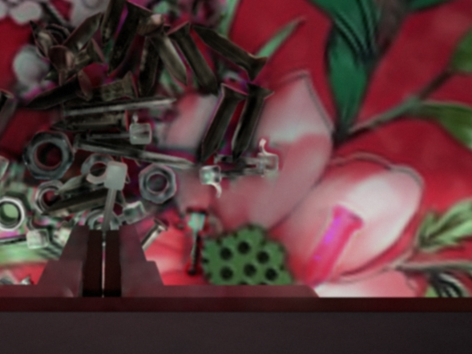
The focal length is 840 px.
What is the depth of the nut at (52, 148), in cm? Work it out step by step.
True size ≈ 1.4 cm
Opposite edges: (33, 176), (64, 133)
Size in the image = √((64 − 33)² + (176 − 133)²) = 53 px
Distance from the camera = focal length × true size ÷ size in the image = 840 × 1.4 ÷ 53 = 22.2 cm
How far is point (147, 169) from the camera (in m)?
0.23
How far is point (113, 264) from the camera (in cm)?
16.4
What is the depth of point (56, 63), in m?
0.22
